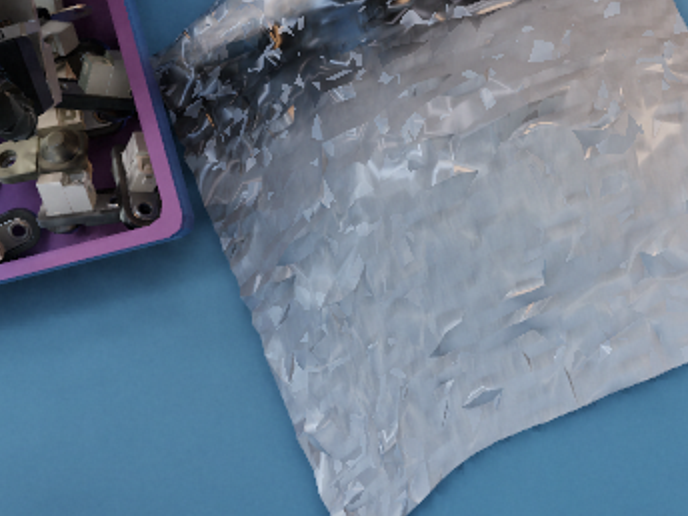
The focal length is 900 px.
Could you estimate how far point [89, 257] is from the camera? Reply in plain English. Roughly 387 millimeters from the viewpoint.
What's the z-distance of point [307, 315] from the camera? Reply in plain English. The depth is 414 millimeters.
So how far away from us is point [627, 449] in this picture? Reply in plain English. Roughly 412 millimeters.
Estimate the distance from the camera to point [285, 27]. Reply in plain English. It's 439 millimeters away.
need distance point [275, 309] to point [217, 211]
Reply in plain English. They're about 56 millimeters apart.
